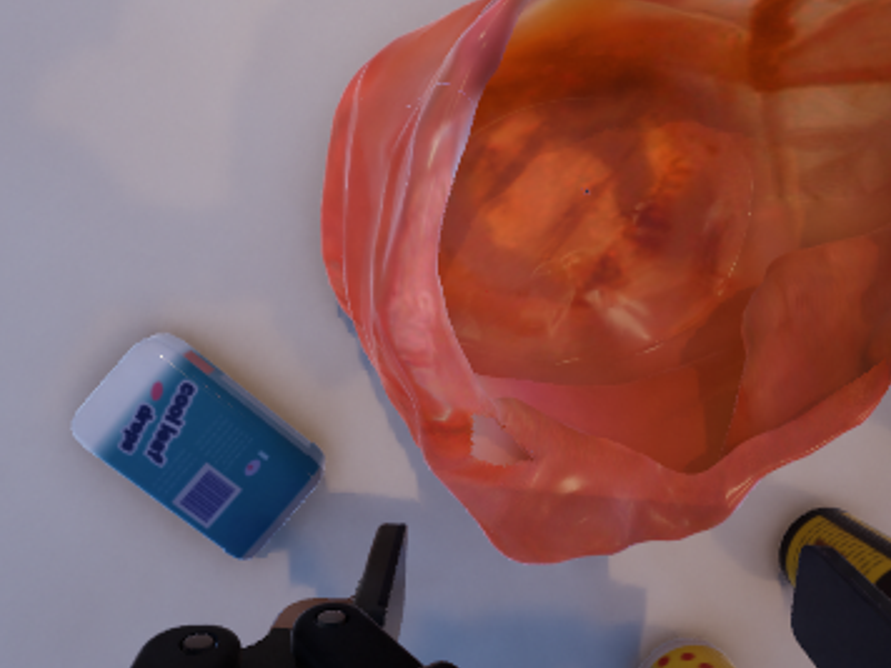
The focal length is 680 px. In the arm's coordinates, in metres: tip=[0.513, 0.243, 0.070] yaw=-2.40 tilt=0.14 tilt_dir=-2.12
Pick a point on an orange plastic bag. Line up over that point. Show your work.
Orange plastic bag: at (782, 36)
Spot straight below the gripper: (541, 474)
Error right in the image ≈ 0.108 m
Error up in the image ≈ 0.164 m
Image right, in the arm's axes = (cos(yaw), sin(yaw)) = (cos(-2.40), sin(-2.40)) = (-0.737, -0.675)
Image up, in the arm's axes = (-sin(yaw), cos(yaw)) = (0.675, -0.737)
Move = error right × image right + error up × image up = 0.108 × (-0.737, -0.675) + 0.164 × (0.675, -0.737) = (0.031, -0.194) m
New position = tip + move = (0.513, 0.243) + (0.031, -0.194) = (0.544, 0.049) m
Length of the move = √(0.031² + (-0.194)²) = 0.196 m
Already lined up (within 0.02 m)? 0.196 ≥ 0.02, so no
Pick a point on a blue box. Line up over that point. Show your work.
Blue box: at (198, 409)
Spot straight below the gripper: (541, 474)
Error right in the image ≈ -0.129 m
Error up in the image ≈ -0.008 m (measured parallel to the ground, though from here the point appears above the landing spot)
Image right, in the arm's axes = (cos(yaw), sin(yaw)) = (cos(-2.40), sin(-2.40)) = (-0.737, -0.675)
Image up, in the arm's axes = (-sin(yaw), cos(yaw)) = (0.675, -0.737)
Move = error right × image right + error up × image up = -0.129 × (-0.737, -0.675) + (-0.008) × (0.675, -0.737) = (0.090, 0.093) m
New position = tip + move = (0.513, 0.243) + (0.090, 0.093) = (0.603, 0.336) m
Length of the move = √(0.090² + 0.093²) = 0.129 m
Already lined up (within 0.02 m)? 0.129 ≥ 0.02, so no
